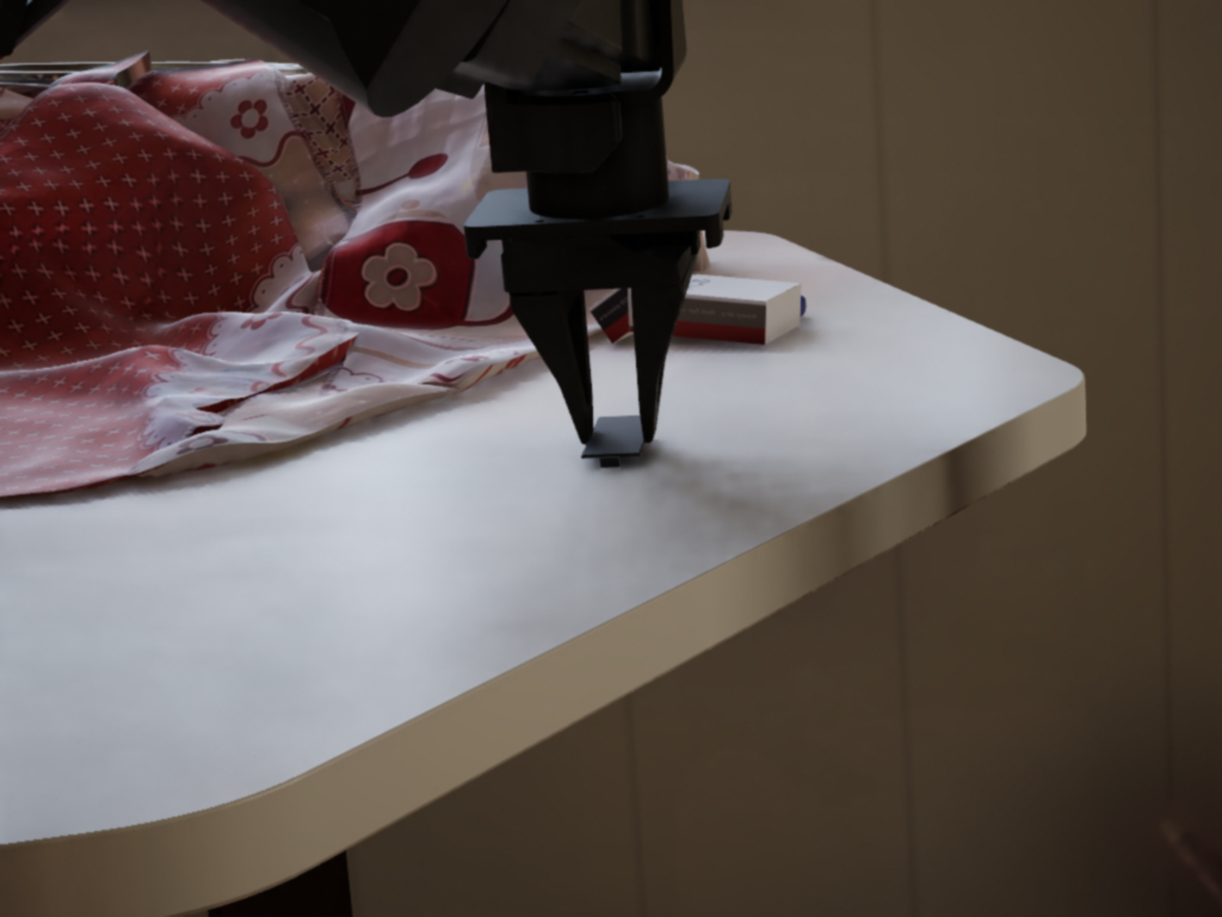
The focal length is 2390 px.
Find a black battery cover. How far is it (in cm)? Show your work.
Position in the image: (629, 434)
Opposite edges: (587, 441), (645, 441)
Span in the image = 645 - 587 = 58 px
True span ≈ 2.5 cm
Distance from the camera = focal length · true span / span in the image = 2390 · 2.5 / 58 = 103.0 cm
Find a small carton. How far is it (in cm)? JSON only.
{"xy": [707, 306], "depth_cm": 122.3}
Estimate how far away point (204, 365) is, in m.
1.172
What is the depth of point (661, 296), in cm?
94.3
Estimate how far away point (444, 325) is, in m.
1.307
